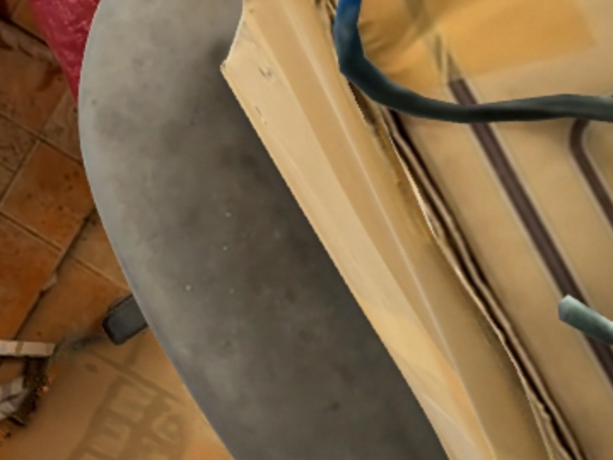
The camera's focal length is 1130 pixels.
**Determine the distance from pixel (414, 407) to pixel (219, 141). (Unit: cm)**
My estimate is 17.0 cm.

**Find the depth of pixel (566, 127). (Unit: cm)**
I'd estimate 23.8 cm.

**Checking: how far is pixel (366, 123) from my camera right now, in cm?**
Looks like 24.1 cm.

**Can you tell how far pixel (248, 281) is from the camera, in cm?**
Its depth is about 58.6 cm.

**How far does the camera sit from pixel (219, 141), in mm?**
That's 578 mm.

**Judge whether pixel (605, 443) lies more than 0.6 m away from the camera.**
Nope.

